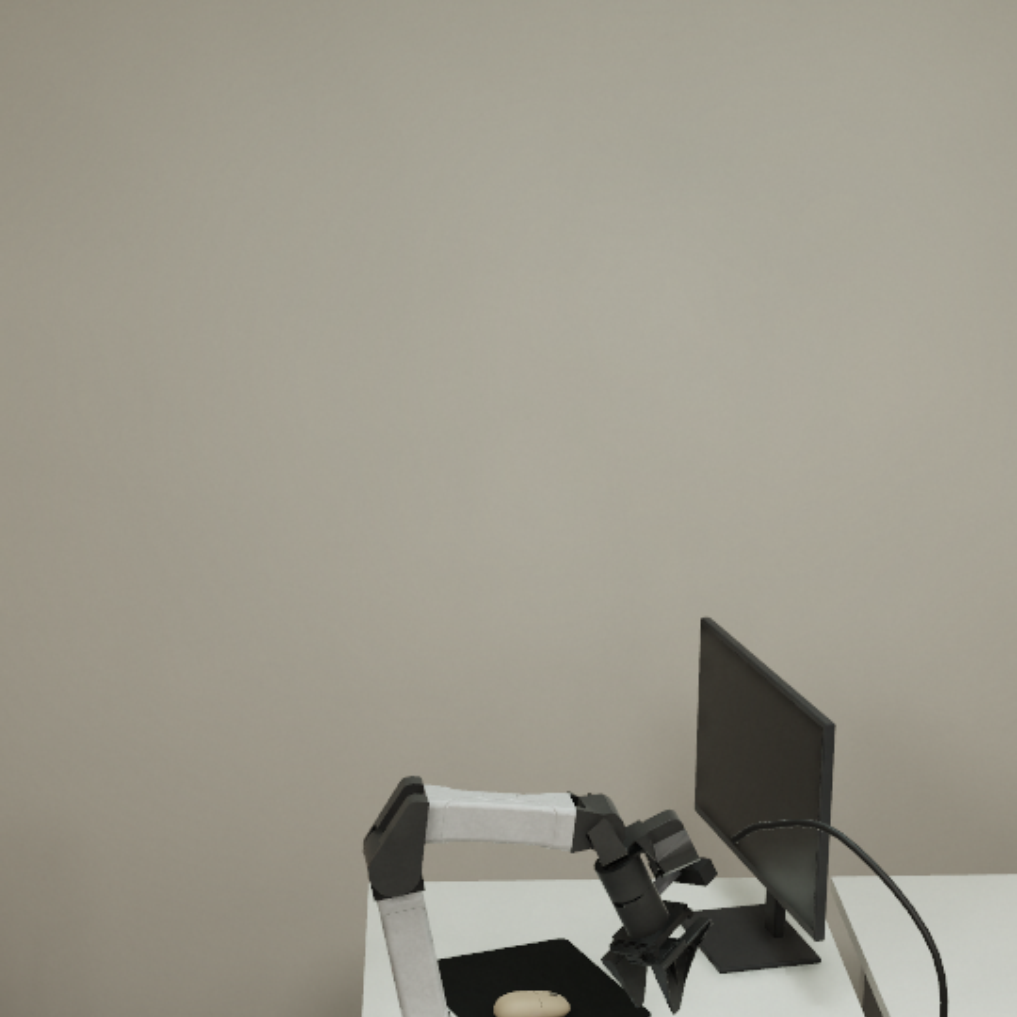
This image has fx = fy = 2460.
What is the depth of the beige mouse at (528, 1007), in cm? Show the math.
True size ≈ 10.7 cm
Edge pixels: (493, 1007), (570, 1007)
Size in the image = 570 - 493 = 77 px
Depth = focal length × true size / size in the image = 2460 × 10.7 / 77 = 341.8 cm
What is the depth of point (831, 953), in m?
3.658
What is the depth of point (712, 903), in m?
3.830
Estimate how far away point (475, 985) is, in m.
3.498
